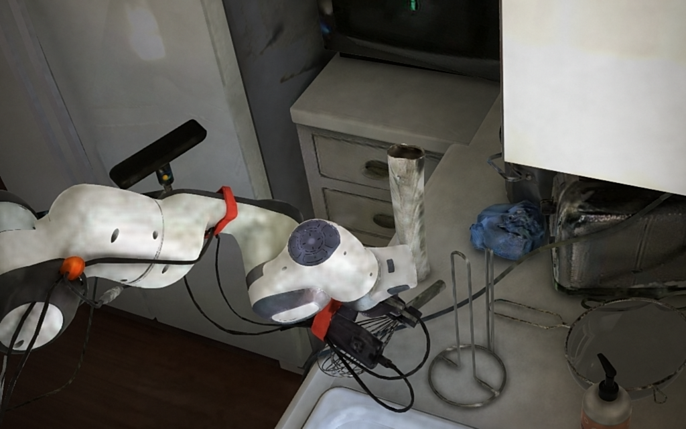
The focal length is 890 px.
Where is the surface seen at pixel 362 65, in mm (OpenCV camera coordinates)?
(48, -364, 2183)

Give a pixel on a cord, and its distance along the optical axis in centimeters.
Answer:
(658, 200), 139.2 centimeters

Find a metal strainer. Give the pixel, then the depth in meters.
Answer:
[633,340], 1.440 meters

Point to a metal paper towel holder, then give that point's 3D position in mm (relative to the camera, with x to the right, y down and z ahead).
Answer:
[458, 351], at (184, 218, 1421)

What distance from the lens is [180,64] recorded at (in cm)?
190.4

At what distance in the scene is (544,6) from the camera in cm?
94.8

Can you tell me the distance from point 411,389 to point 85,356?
71.54 inches

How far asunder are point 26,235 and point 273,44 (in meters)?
1.17

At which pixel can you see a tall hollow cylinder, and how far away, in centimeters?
(400, 161), 144.2 centimeters

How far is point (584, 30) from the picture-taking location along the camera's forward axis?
946 mm

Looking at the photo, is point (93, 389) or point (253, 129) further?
point (93, 389)

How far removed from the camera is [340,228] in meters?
1.21

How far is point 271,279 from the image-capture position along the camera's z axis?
4.019ft

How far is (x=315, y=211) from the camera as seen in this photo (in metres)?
2.29

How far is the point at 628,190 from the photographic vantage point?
1.46 metres

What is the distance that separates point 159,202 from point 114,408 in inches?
68.01

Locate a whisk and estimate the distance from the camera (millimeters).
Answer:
[424, 296], 1499 millimeters

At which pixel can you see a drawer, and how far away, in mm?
(341, 163), 2127 mm

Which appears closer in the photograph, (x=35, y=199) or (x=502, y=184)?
(x=502, y=184)

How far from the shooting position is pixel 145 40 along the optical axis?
6.246 feet

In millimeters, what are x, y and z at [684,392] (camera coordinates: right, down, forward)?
(525, 273, 1372)

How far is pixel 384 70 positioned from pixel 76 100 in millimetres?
749

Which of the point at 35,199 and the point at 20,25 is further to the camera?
the point at 35,199
